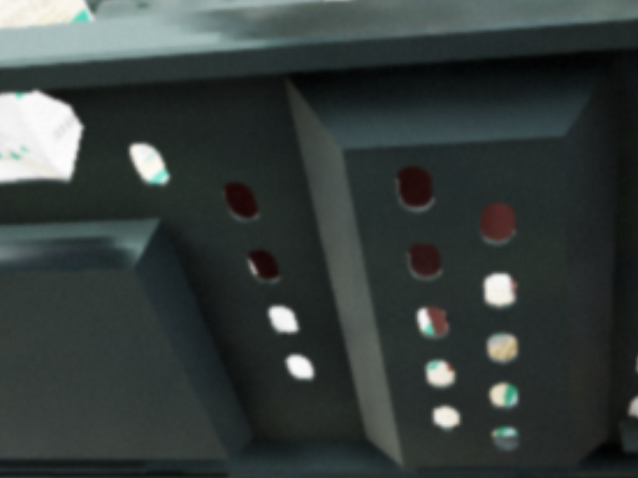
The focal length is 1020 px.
Is point x=145, y=453 farther from the camera than point x=444, y=358, or is it the other way around?
point x=145, y=453
Estimate the camera's range to point x=244, y=358.
35.2 cm
Point x=383, y=77 and point x=323, y=442: which of them is farther from the lens?
point x=323, y=442
Tell me how far it is between point x=244, y=358 and point x=444, y=358.
7.4 cm
Find how much deeper point x=629, y=442 is than point x=200, y=19 in this image.
13.6 cm
What is the direct line distance between point x=629, y=442 and point x=145, y=453?
18.0 cm
